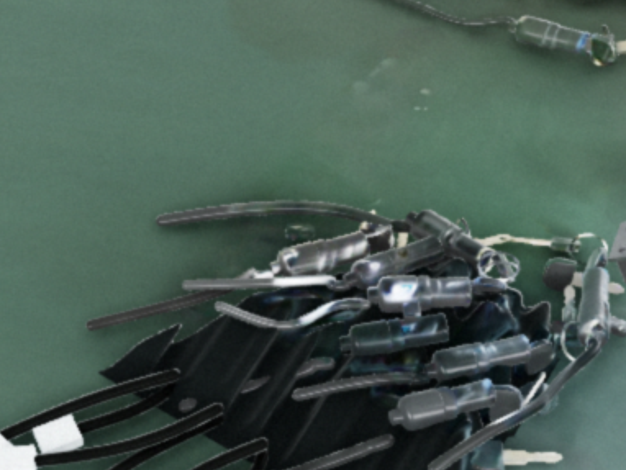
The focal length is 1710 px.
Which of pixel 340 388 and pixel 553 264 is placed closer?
pixel 340 388

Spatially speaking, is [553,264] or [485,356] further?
[553,264]

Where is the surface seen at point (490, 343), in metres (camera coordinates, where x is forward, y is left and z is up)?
(1.023, -0.106, -0.065)

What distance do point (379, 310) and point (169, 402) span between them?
0.139 m

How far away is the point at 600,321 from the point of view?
1.037 metres

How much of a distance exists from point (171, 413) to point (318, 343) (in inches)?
3.88

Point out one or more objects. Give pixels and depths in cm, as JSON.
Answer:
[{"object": "dark connector", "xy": [576, 41], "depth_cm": 126.5}]

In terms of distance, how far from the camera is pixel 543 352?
3.373 ft

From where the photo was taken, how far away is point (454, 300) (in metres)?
1.034

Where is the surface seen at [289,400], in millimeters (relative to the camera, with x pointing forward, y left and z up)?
(1021, 14, -99)

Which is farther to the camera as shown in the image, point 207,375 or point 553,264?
point 553,264

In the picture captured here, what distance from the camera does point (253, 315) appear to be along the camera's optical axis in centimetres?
102.8

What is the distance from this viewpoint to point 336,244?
1072mm

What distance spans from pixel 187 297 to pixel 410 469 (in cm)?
18.8

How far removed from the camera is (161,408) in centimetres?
101.9

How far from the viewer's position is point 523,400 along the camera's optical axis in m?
1.011

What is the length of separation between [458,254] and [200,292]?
0.530 feet

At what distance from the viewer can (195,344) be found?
1.041 meters
